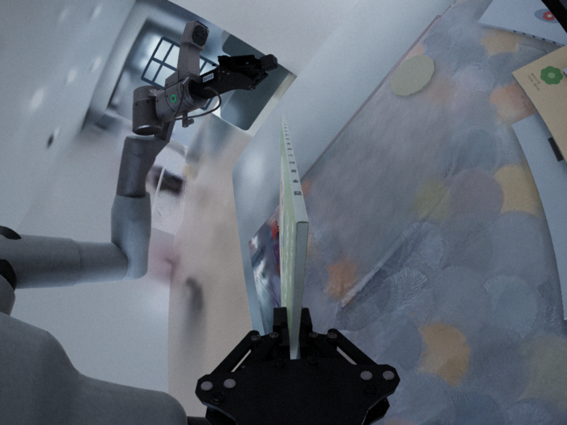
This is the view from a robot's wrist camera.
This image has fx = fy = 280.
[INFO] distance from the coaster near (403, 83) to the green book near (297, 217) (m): 0.327
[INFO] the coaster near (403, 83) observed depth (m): 0.332
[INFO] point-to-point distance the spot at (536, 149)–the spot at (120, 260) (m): 0.644
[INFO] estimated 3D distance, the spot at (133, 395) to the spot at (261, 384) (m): 0.262
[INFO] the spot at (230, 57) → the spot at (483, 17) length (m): 0.353
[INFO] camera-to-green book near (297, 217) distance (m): 0.106
